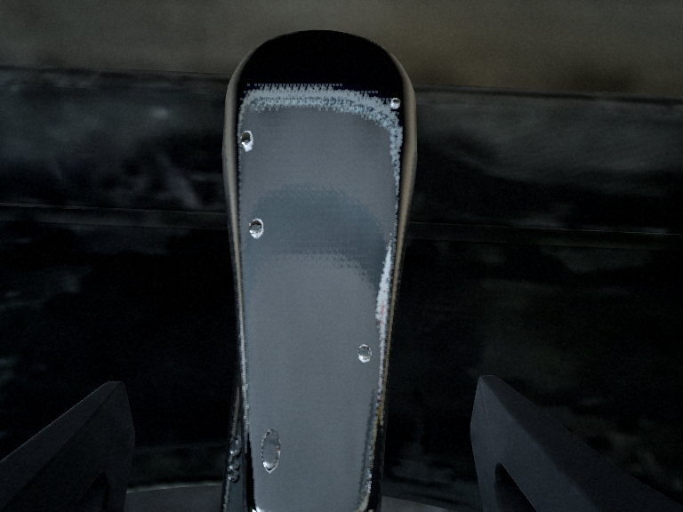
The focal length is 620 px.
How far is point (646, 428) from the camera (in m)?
0.225
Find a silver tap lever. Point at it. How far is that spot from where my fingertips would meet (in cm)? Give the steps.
Where the fingertips would meet: pixel (304, 405), depth ≈ 11.0 cm
Silver tap lever: pixel (336, 151), depth ≈ 13.9 cm
Forward = object depth − fingertip depth = 13.9 − 11.0 = 2.9 cm
Right of the fingertips ≈ 0.5 cm
Down from the fingertips ≈ -5.0 cm
Distance = √(forward² + right² + down²) = √(2.9² + 0.5² + (-5.0)²) = 5.8 cm
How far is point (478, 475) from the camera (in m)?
0.108
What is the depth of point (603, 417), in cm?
22.8
